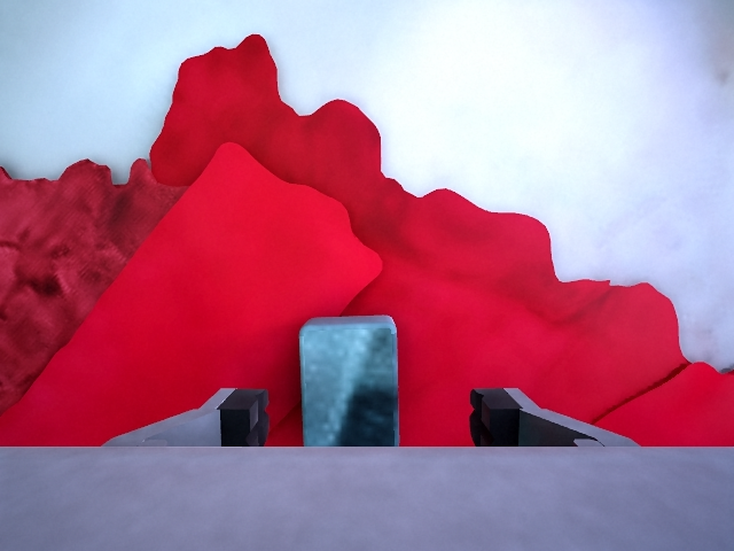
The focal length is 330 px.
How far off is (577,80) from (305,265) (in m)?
0.174

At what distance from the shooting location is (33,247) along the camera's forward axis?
0.575 feet

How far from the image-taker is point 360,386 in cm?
15.1

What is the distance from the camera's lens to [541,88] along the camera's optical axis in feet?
0.568

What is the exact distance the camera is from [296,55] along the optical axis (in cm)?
17.4

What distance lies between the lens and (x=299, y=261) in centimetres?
17.2

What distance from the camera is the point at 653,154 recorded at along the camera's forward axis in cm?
17.4

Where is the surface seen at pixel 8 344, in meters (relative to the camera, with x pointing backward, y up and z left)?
(-0.176, -0.038, 0.194)

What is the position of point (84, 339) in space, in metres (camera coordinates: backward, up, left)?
(-0.173, -0.034, 0.150)

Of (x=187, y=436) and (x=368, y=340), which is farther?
(x=368, y=340)

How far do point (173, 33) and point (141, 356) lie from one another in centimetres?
17.3

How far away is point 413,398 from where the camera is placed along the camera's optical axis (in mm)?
181

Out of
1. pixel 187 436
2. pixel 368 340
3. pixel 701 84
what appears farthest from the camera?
pixel 701 84

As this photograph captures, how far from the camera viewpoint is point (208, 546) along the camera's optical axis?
0.038 metres

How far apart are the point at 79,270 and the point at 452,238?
0.201 meters

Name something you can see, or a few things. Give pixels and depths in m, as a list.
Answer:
- small box (340, 412): 0.152 m

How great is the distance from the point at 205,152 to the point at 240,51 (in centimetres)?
5.6
